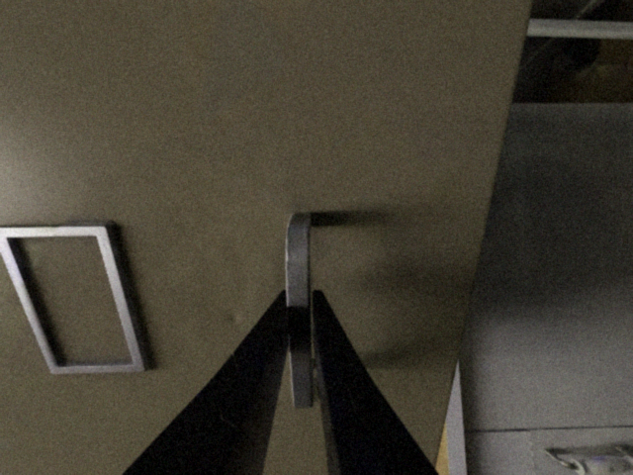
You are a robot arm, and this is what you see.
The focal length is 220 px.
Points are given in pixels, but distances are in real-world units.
**Question:** Say how far the spot at pixel column 449, row 231 is from the spot at pixel column 231, row 339.
**Answer:** ~5.2 inches

**Question:** Say how far the spot at pixel column 469, row 326 is from the spot at pixel column 43, row 72.
**Answer:** ~21.3 inches

**Question:** Say how far the spot at pixel column 149, row 20 is from the spot at pixel column 340, row 34.
**Answer:** ~2.9 inches

**Question:** Say the depth of the spot at pixel column 469, row 326.
**Answer:** ~15.5 inches

**Question:** Which is further into the scene, the spot at pixel column 231, row 339 or the spot at pixel column 340, row 34?
**Answer:** the spot at pixel column 231, row 339

**Question:** what is distance of the spot at pixel column 149, row 20 to the camera
**Answer:** ~3.3 inches

**Question:** What's the camera depth reading for the spot at pixel column 110, row 51?
**Answer:** ~3.4 inches

